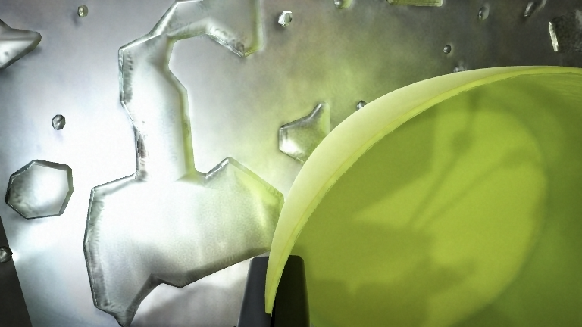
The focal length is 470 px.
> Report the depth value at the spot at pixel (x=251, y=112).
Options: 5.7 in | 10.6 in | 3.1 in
5.7 in
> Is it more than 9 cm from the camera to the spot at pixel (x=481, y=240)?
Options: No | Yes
Yes
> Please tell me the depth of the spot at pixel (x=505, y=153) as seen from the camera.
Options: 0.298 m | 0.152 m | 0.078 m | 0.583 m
0.152 m
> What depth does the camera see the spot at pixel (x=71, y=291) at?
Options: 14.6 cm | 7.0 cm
14.6 cm
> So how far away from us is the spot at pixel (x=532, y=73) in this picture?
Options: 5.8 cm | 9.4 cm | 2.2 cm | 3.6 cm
9.4 cm
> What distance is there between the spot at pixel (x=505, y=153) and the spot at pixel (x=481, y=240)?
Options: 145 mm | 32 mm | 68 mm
32 mm
